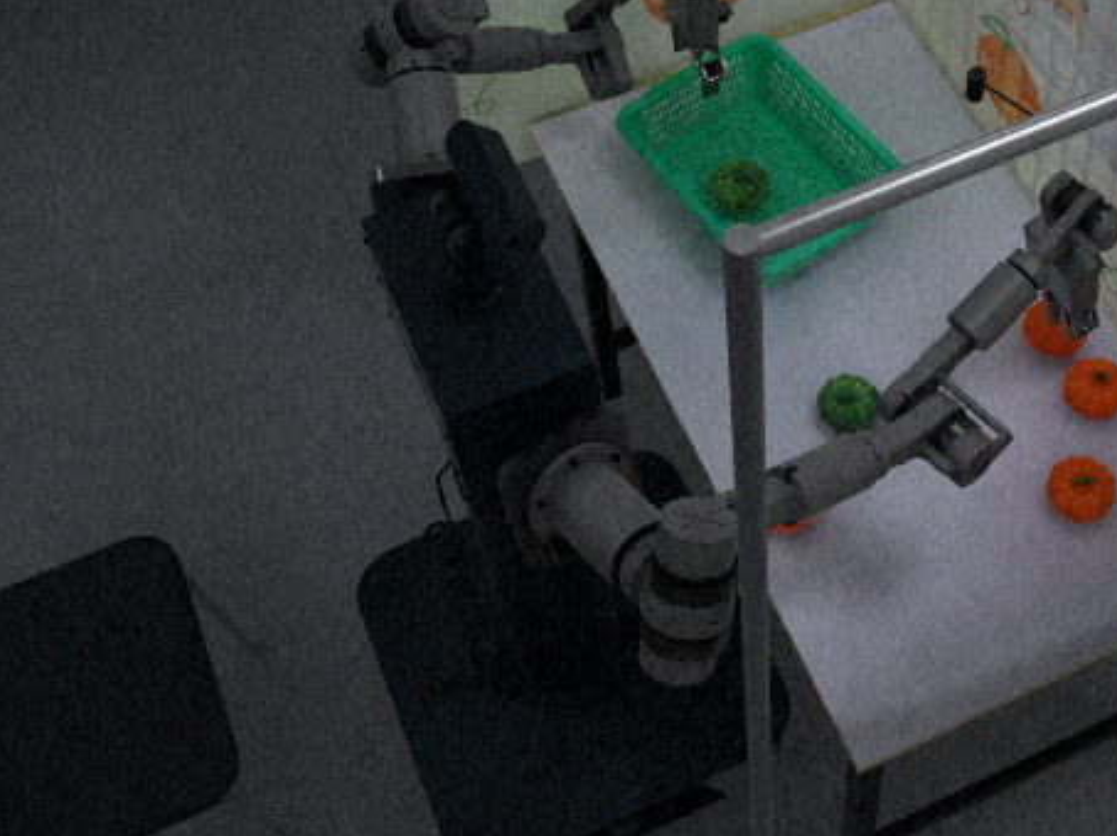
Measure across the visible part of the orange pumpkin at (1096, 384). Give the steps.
Real size: about 8.2 cm
Edges: (1096, 356), (1096, 419)
Apparent size = 419 - 356 = 63 px
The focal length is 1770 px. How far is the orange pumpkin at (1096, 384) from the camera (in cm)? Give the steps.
Depth = focal length * real size / apparent size = 1770 * 8.2 / 63 = 230.4 cm
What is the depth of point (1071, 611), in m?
2.115
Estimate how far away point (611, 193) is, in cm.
249.4
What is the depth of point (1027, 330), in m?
2.301
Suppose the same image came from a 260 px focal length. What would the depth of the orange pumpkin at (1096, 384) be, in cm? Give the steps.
Depth = focal length * real size / apparent size = 260 * 8.2 / 63 = 33.8 cm
